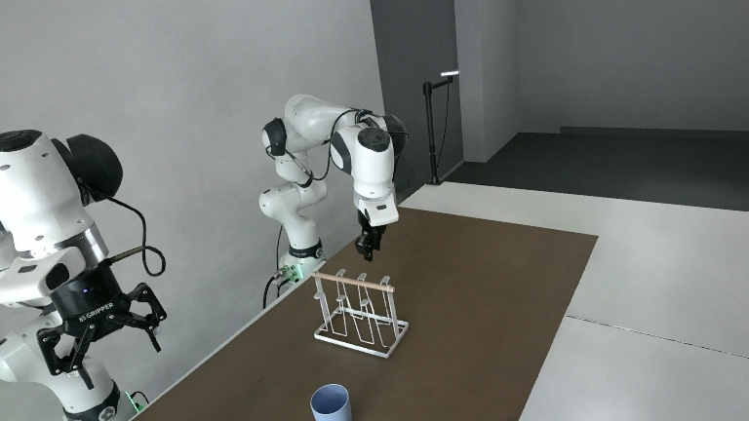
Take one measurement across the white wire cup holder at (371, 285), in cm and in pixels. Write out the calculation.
Actual size ≈ 19.9 cm
Edge pixels: (352, 348), (364, 272)
Apparent size = √((364 − 352)² + (348 − 272)²) = 77 px
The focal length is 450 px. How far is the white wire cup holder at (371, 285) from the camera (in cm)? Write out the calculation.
Depth = focal length × actual size ÷ apparent size = 450 × 19.9 ÷ 77 = 116.3 cm
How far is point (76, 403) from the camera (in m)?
1.075
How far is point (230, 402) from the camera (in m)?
1.087
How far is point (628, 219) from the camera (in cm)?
162.2
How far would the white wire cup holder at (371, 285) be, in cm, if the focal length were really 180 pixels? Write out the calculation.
Depth = focal length × actual size ÷ apparent size = 180 × 19.9 ÷ 77 = 46.5 cm
